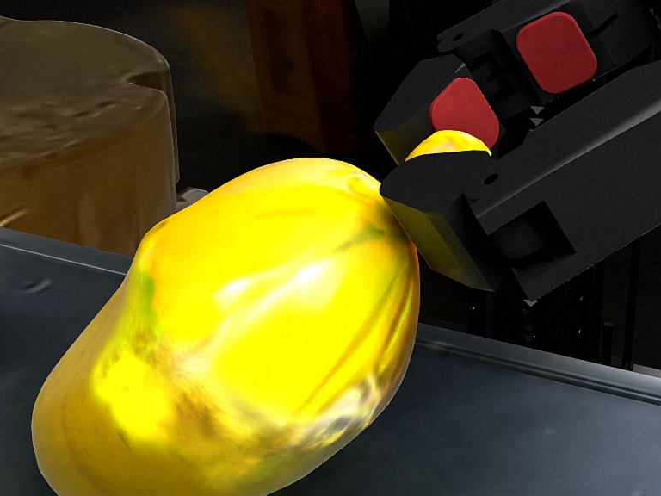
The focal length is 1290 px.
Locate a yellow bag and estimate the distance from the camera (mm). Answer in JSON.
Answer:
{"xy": [229, 362], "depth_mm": 495}

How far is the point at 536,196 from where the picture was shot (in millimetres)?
428

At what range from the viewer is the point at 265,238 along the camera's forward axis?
0.497 m

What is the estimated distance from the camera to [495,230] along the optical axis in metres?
0.431

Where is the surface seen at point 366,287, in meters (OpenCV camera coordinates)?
(0.014, 0.015, 0.494)

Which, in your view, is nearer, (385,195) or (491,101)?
(385,195)

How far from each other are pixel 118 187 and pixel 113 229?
42 mm

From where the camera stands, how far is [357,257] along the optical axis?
19.44 inches

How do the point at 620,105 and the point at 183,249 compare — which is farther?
the point at 183,249

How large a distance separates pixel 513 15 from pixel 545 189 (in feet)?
0.481

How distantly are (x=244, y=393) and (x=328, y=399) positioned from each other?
0.033 meters

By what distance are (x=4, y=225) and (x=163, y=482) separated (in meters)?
0.693

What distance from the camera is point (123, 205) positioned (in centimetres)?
125.7

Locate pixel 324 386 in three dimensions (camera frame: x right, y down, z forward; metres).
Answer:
(-0.002, 0.053, 0.495)

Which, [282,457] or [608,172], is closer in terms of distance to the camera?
[608,172]

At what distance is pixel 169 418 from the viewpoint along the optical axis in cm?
51.2

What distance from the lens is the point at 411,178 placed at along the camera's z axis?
483 millimetres

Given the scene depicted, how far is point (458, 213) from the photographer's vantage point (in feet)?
1.476
